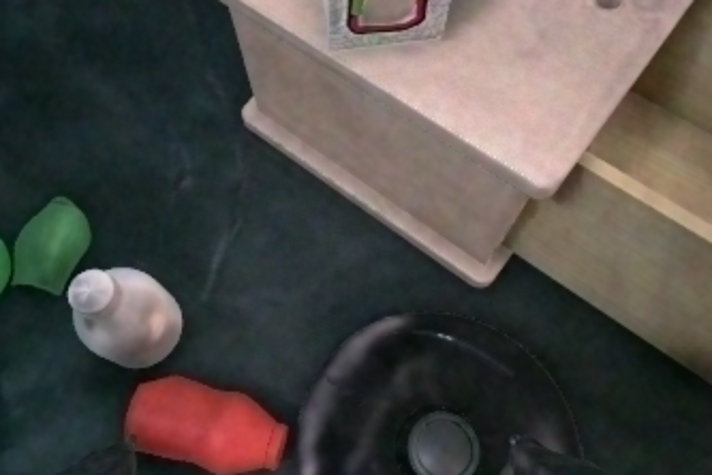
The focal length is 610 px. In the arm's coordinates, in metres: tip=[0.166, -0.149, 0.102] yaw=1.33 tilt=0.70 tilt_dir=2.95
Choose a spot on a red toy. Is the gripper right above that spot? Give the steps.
Red toy: pixel (206, 422)
Spot straight below the gripper: (340, 469)
Offset right in the image ≈ -0.050 m
Offset up in the image ≈ 0.016 m
Image right, in the arm's axes = (cos(yaw), sin(yaw)) = (cos(1.33), sin(1.33)) = (0.238, 0.971)
Image up, in the arm's axes = (-sin(yaw), cos(yaw)) = (-0.971, 0.238)
Move = offset right × image right + offset up × image up = -0.050 × (0.238, 0.971) + 0.016 × (-0.971, 0.238) = (-0.027, -0.045) m
New position = tip + move = (0.166, -0.149) + (-0.027, -0.045) = (0.139, -0.194) m
Length of the move = √((-0.027)² + (-0.045)²) = 0.052 m
Lined up (within 0.02 m)? 0.052 ≥ 0.02, so no
